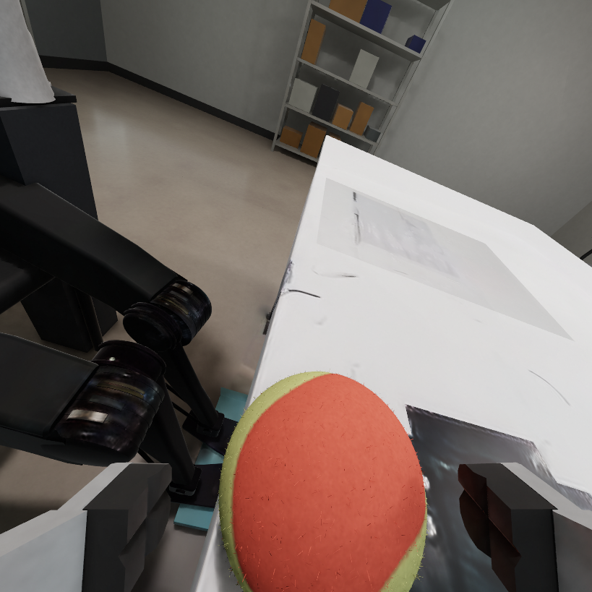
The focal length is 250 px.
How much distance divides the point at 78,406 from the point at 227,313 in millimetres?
822

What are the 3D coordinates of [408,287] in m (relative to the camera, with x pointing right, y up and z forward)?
(0.124, 0.013, 0.265)

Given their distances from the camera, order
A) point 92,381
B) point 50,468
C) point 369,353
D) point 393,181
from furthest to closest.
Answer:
1. point 50,468
2. point 393,181
3. point 92,381
4. point 369,353

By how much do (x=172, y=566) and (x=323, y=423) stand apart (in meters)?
0.822

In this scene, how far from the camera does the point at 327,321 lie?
191 millimetres

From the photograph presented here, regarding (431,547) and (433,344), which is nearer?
(431,547)

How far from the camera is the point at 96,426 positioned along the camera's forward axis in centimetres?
28.4

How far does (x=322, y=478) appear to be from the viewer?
63 millimetres

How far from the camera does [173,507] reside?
2.193 ft

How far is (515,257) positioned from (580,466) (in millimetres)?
443

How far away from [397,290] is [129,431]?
341mm

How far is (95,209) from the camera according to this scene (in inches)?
24.17

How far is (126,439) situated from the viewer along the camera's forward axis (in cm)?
30.0

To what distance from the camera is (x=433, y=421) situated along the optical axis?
16.1 centimetres

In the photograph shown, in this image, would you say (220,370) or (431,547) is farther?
(220,370)

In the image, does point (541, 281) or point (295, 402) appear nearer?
point (295, 402)

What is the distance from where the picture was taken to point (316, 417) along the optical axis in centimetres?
7.3

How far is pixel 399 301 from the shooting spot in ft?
0.789

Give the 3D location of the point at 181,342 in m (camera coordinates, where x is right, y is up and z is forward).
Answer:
(-0.204, -0.077, 0.457)

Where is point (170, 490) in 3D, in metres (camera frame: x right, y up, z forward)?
(-0.287, -0.440, 0.620)

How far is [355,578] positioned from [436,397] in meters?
0.145

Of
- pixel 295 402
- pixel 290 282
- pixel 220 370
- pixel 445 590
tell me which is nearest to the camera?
pixel 295 402

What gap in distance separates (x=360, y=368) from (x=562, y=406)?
0.193 metres
